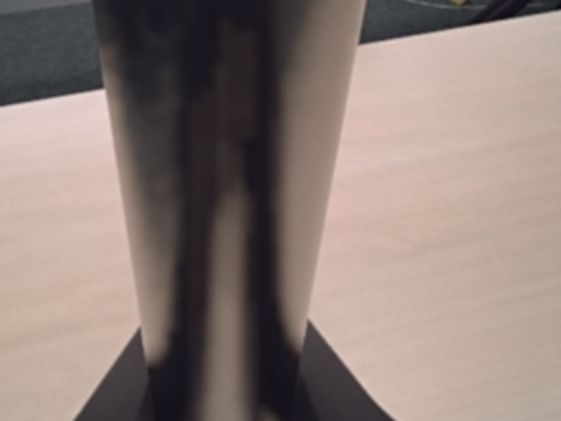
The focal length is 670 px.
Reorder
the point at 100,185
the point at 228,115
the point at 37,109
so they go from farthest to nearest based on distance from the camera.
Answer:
the point at 37,109, the point at 100,185, the point at 228,115

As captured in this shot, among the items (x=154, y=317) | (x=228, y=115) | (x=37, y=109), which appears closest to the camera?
(x=228, y=115)

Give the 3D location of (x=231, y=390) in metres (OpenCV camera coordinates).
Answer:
(-0.005, 0.018, 0.067)

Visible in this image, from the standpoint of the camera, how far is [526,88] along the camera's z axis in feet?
1.617

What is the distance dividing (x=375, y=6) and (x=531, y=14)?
377 mm

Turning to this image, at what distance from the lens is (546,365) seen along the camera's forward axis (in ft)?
1.160

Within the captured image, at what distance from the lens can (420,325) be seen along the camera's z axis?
36.1cm

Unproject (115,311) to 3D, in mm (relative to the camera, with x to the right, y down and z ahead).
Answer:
(-87, 53, 350)

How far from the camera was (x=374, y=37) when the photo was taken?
61.79 inches

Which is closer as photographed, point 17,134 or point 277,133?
point 277,133

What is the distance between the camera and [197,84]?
0.125ft

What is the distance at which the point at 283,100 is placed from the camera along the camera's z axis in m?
0.040

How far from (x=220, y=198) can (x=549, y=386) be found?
34.1cm

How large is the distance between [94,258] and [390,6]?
1.439 meters

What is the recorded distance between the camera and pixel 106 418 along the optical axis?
76mm

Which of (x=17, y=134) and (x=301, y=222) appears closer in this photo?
(x=301, y=222)

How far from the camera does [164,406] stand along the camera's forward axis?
75 millimetres

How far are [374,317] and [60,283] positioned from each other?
16.9 centimetres

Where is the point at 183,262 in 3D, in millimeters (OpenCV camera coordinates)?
(-7, 4, 52)

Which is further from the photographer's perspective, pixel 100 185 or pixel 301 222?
pixel 100 185

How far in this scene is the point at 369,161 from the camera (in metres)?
0.435

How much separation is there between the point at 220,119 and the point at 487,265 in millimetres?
371

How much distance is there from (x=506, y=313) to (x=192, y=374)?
33.3 centimetres
